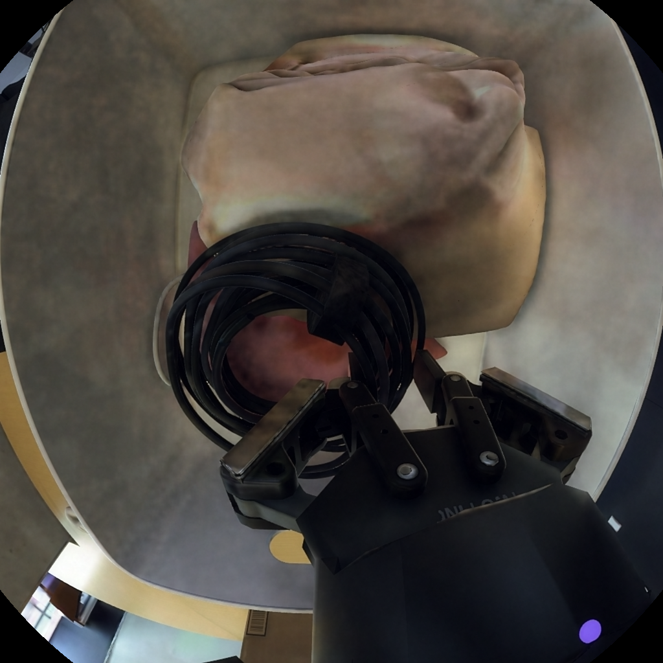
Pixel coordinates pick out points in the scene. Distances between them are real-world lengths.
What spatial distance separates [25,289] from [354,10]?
0.26 meters

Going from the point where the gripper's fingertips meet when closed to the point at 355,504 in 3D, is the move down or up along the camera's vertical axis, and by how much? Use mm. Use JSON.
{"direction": "down", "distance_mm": 26}

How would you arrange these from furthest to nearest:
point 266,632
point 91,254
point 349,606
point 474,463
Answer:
point 266,632 → point 91,254 → point 474,463 → point 349,606

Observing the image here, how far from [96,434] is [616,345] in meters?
0.28

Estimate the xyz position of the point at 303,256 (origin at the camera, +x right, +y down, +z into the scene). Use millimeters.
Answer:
(-12, -33, 125)

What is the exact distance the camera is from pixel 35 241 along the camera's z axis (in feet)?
0.25

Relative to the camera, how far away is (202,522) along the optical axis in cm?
16.3

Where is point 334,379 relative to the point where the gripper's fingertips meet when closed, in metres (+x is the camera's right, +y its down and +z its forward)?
(-0.032, 0.004, -0.031)

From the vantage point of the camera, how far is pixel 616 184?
8.4 cm

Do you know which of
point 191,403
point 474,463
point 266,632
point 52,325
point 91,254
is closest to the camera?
point 474,463

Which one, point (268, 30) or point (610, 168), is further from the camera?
point (268, 30)

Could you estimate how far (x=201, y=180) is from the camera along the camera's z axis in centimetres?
12.3

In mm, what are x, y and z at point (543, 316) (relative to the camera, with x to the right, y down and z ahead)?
(145, -10, 161)

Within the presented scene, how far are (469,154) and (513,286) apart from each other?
0.10 m

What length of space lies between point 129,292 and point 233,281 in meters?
0.10

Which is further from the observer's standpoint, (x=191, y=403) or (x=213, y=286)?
(x=191, y=403)

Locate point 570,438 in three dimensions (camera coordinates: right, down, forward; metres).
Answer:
(0.086, 0.038, 0.074)

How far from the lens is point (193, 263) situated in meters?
0.14

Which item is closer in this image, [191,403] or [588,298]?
[588,298]

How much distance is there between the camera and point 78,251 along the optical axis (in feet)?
0.34

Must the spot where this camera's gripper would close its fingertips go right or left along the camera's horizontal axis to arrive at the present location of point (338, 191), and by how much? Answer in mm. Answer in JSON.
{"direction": "left", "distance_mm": 30}

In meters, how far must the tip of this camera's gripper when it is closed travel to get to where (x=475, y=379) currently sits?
0.13

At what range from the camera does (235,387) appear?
0.18 meters

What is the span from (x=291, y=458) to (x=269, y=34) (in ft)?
0.93

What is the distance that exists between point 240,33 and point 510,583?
30.1 cm

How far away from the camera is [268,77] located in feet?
0.36

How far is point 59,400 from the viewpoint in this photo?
9.2cm
